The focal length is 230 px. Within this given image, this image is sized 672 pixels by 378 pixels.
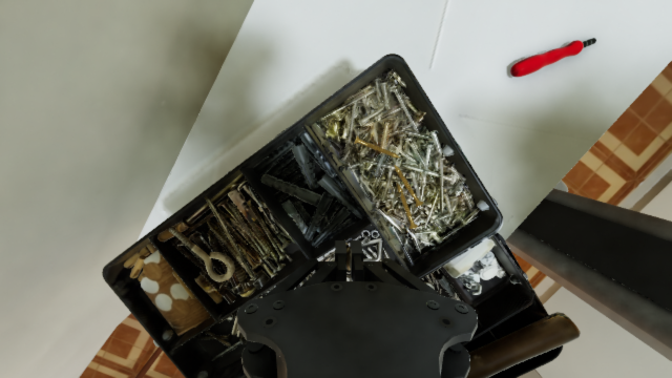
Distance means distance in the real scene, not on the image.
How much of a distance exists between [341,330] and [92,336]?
27.46 inches

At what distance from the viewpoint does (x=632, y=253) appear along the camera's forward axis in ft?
1.22

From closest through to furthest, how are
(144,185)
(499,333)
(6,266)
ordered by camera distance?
(6,266) → (499,333) → (144,185)

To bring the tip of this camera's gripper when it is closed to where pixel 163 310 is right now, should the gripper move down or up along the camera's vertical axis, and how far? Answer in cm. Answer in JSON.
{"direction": "down", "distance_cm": 7.0}

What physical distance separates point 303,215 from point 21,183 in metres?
0.23

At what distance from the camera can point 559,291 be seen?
47.12 inches

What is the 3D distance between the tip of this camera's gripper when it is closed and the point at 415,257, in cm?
7.5

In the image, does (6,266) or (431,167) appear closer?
(431,167)

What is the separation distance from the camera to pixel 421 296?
0.10 m

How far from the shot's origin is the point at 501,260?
233 mm

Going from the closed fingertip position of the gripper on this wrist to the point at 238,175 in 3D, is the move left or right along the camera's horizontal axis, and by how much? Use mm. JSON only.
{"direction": "left", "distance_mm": 85}

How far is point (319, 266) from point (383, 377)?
0.222 feet

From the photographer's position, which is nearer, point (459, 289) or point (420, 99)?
point (420, 99)

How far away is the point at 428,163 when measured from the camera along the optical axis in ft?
0.57

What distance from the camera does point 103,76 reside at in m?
0.20

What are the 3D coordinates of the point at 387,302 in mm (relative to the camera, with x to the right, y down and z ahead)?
(21, 45, 92)

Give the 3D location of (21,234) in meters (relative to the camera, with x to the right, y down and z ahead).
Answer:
(-0.286, 0.042, 0.210)

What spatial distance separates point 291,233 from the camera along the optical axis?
18.1cm

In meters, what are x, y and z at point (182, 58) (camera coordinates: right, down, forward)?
(-0.176, -0.150, 0.265)

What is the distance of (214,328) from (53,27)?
0.845 feet

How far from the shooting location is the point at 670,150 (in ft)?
3.70

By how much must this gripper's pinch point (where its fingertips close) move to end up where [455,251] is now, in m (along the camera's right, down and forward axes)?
(0.082, 0.006, 0.017)

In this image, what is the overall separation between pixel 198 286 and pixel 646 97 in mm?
1829

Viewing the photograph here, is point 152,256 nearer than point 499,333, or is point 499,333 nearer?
point 152,256

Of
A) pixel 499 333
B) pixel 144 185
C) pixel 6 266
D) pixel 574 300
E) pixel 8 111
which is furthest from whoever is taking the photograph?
pixel 574 300

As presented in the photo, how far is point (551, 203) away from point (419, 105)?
569 mm

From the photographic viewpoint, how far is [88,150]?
0.734 feet
